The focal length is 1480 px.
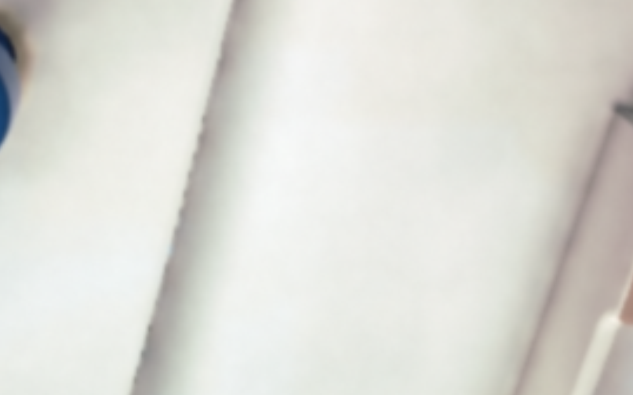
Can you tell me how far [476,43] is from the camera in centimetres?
16.1

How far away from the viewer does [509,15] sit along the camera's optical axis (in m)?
0.160

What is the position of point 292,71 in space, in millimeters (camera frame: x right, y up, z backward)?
(-3, 13, -159)

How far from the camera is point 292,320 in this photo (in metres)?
0.168

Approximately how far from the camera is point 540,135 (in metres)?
0.164

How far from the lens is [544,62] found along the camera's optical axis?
162mm

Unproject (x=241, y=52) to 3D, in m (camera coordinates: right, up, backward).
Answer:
(-0.008, 0.015, -0.158)

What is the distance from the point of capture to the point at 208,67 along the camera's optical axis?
0.149 meters

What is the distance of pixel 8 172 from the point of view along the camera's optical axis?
15.0cm

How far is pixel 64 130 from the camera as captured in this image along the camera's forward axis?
0.150m

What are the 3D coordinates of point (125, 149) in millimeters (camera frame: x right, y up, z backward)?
(-20, 5, -151)

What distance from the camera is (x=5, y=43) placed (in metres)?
0.146
